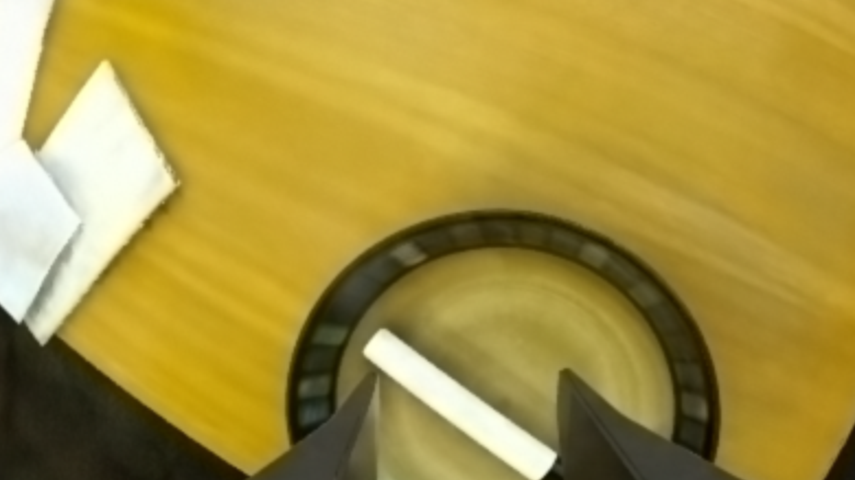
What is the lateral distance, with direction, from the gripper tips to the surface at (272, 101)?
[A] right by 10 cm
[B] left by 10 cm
[B] left by 10 cm

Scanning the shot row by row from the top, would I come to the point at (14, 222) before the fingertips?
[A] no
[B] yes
[B] yes

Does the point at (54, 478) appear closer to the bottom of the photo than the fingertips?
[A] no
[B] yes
[B] yes

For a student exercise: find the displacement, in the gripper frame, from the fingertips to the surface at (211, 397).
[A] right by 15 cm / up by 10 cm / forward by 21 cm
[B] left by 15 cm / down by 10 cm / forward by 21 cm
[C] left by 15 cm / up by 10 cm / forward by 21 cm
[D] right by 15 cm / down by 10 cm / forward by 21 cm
[B] left by 15 cm / down by 10 cm / forward by 21 cm

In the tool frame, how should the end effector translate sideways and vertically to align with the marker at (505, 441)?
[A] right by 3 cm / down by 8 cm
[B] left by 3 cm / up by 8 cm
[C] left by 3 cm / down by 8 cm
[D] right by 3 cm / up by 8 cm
[A] right by 3 cm / down by 8 cm

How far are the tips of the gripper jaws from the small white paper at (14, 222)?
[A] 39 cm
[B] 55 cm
[A] 39 cm

